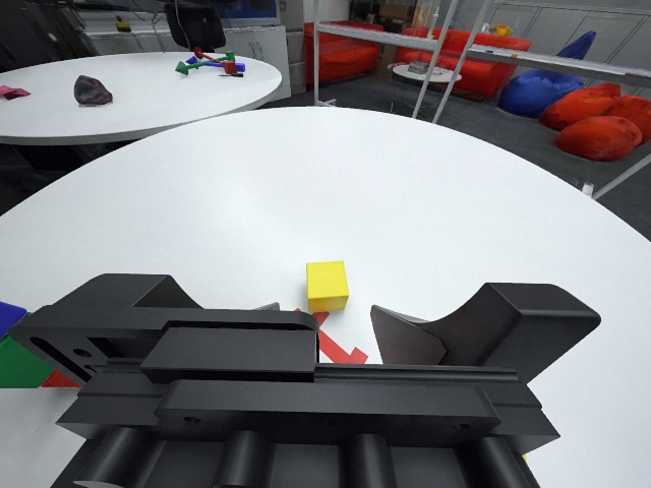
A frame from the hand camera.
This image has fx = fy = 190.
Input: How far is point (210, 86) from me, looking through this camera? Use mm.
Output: 820 mm
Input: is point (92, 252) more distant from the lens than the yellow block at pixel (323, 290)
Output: yes
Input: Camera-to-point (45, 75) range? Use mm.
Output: 840 mm
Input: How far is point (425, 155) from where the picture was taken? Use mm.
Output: 533 mm
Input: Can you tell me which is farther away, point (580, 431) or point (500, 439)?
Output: point (580, 431)
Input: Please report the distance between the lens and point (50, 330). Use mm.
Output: 37 mm
